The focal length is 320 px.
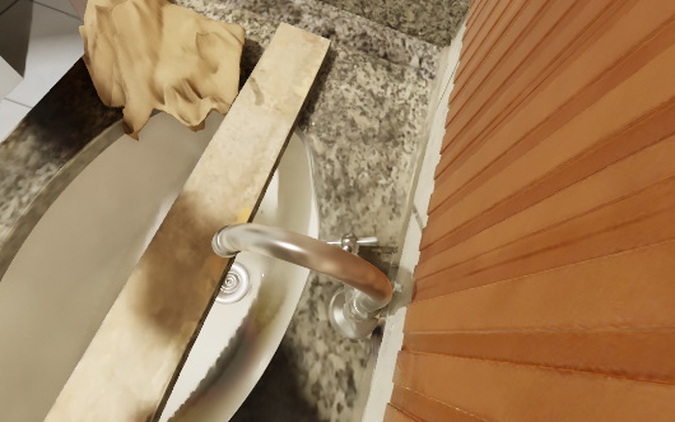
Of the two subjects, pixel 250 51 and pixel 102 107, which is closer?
pixel 102 107

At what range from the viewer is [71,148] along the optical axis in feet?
1.096

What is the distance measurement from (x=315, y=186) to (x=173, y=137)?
217mm

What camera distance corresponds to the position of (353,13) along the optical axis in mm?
471

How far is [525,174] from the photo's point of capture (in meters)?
0.155

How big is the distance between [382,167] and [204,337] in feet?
1.073

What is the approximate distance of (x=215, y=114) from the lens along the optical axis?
436 millimetres

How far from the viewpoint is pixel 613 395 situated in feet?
0.269

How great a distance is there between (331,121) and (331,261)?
0.274 metres

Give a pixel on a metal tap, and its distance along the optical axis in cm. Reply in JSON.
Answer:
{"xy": [344, 314], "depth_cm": 30.2}

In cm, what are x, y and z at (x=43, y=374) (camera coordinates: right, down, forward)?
(-29.5, 16.4, 33.2)

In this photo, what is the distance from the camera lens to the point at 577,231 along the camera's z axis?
11.4 centimetres

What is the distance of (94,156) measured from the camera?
0.352m

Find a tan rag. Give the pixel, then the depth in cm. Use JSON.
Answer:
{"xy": [129, 26], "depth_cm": 32.9}

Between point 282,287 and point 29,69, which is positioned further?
point 29,69

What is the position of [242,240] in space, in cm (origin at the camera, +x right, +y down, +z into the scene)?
(-5.0, 1.5, 16.9)

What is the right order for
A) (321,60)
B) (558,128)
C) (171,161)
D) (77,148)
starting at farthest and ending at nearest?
(171,161) > (321,60) > (77,148) > (558,128)

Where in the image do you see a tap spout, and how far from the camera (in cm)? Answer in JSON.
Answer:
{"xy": [368, 279], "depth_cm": 16.7}

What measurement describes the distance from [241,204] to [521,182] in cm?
24.7

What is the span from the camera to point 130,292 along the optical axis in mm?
274
